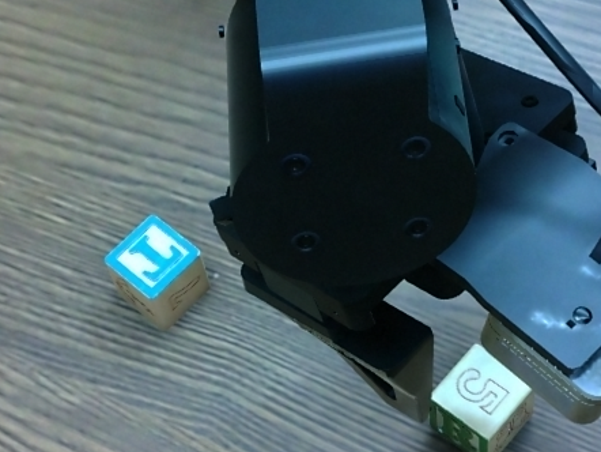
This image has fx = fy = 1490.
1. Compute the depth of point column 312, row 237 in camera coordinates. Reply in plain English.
Point column 312, row 237 has a depth from the camera of 34.5 cm.
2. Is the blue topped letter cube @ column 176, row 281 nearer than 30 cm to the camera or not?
No
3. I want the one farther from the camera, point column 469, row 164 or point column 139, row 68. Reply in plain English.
Out of point column 469, row 164 and point column 139, row 68, the one further from the camera is point column 139, row 68.
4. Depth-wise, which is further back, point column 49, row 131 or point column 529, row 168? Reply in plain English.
Looking at point column 49, row 131 and point column 529, row 168, the one further back is point column 49, row 131.
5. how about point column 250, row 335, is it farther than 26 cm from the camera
Yes
